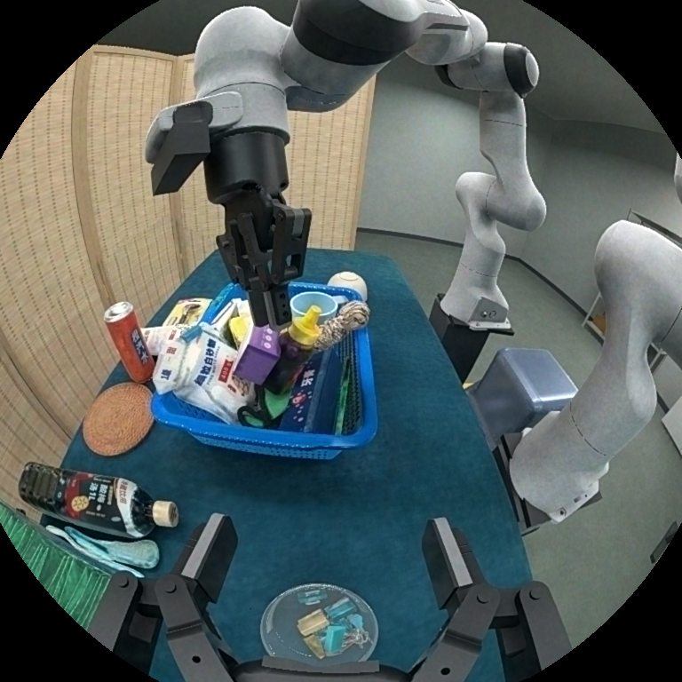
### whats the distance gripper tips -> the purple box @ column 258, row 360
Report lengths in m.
0.26 metres

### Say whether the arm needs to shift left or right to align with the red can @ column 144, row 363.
left

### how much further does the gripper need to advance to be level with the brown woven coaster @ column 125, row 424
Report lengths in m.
0.20 metres

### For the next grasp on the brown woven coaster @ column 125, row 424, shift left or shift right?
left

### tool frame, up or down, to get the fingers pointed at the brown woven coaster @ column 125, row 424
down

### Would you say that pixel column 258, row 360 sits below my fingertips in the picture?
no

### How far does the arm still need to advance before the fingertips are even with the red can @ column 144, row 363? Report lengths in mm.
280 millimetres

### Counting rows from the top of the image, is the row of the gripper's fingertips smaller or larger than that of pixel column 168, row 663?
smaller

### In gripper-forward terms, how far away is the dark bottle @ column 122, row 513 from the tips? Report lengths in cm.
5 centimetres

